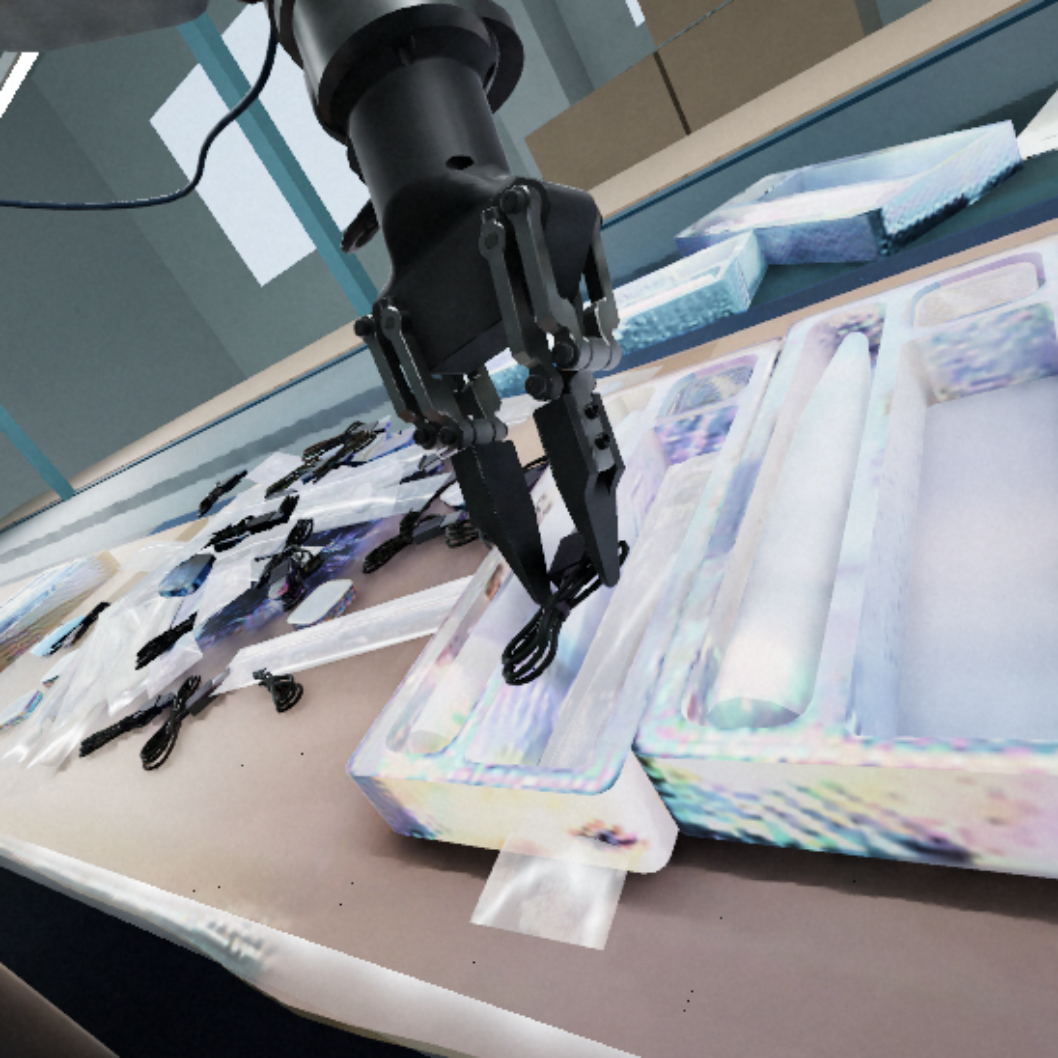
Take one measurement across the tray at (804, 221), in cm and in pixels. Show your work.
Actual span: about 26.2 cm
Edges: (679, 250), (1019, 172)
Span in the image = sqrt((1019 - 679)^2 + (250 - 172)^2) = 349 px
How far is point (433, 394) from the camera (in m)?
0.257
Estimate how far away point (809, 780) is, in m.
0.166
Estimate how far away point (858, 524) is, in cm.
21.8
